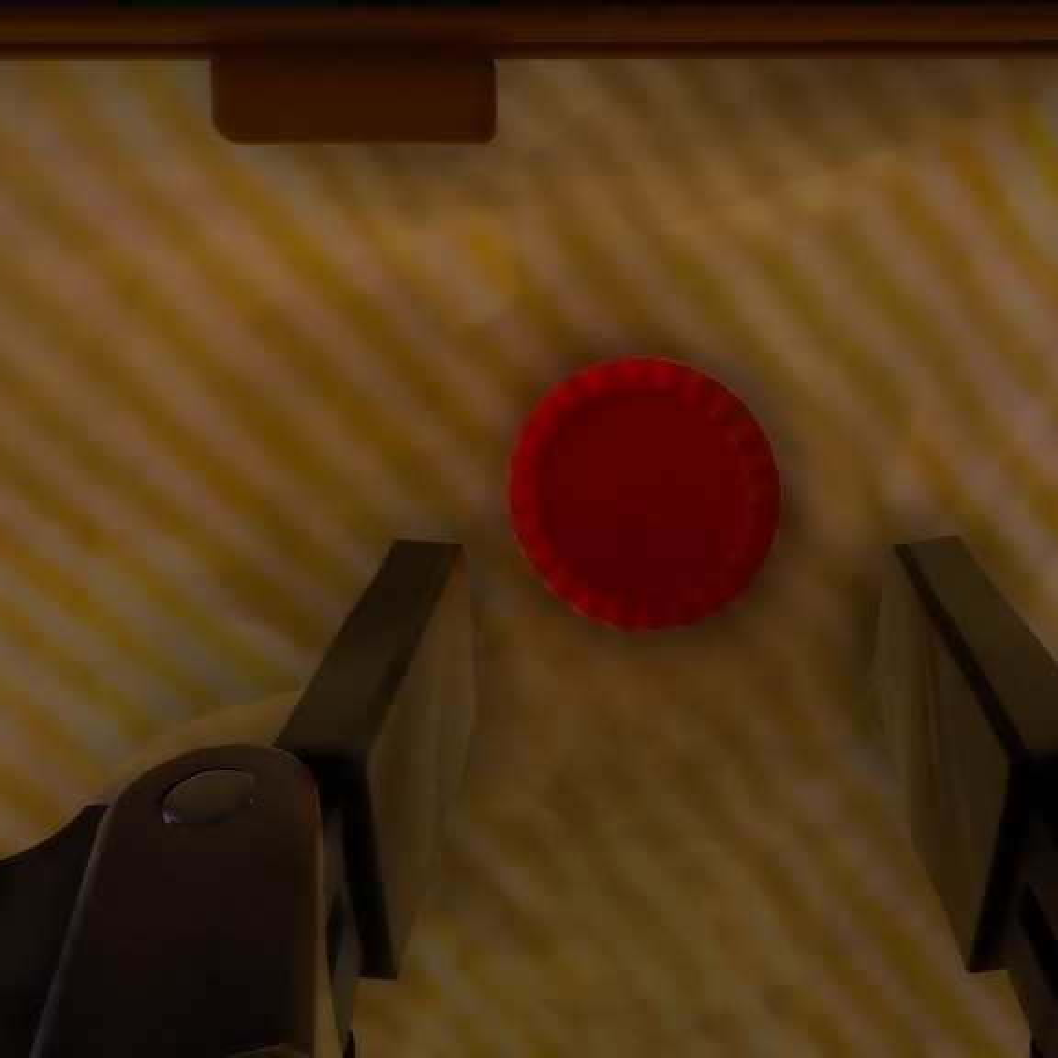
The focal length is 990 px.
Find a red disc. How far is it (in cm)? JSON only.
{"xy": [664, 471], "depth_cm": 11.6}
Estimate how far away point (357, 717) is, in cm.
7.0
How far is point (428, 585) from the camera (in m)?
0.09
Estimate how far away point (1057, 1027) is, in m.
0.06
